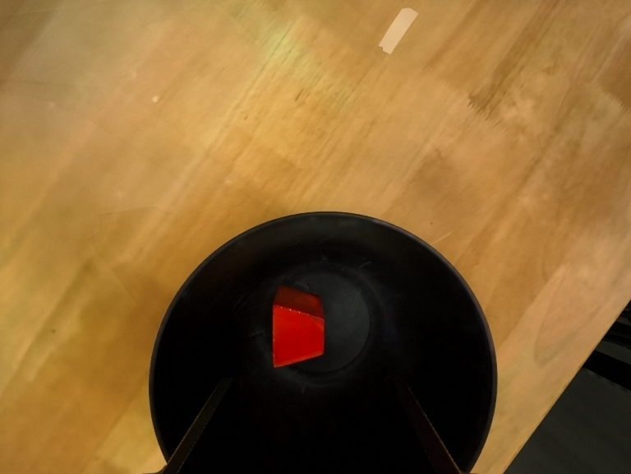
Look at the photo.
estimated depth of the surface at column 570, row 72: 6.3 in
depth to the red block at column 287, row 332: 4.4 in
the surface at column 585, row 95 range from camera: 6.3 in
